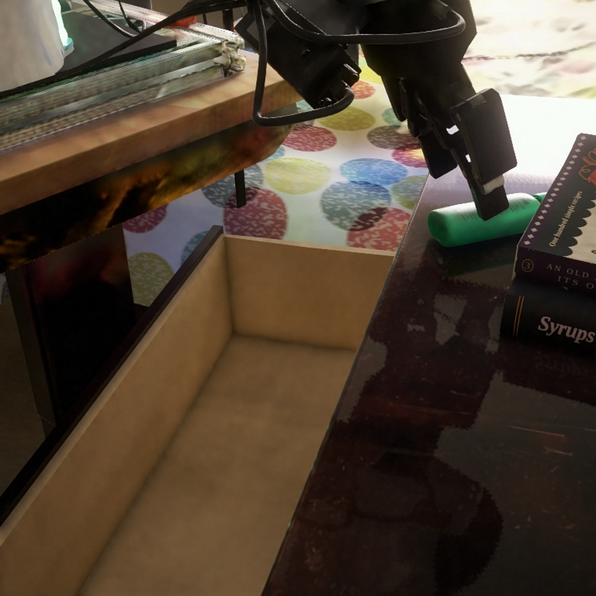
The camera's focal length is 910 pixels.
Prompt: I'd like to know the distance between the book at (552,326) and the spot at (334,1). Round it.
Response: About 24 centimetres.

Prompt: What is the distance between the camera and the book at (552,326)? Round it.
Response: About 54 centimetres.

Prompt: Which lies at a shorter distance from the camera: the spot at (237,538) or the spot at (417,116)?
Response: The spot at (417,116).

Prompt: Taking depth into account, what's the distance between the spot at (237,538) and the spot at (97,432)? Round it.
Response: About 16 centimetres.

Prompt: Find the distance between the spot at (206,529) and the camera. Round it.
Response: About 82 centimetres.

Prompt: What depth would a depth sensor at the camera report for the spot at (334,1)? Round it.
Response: About 57 centimetres.

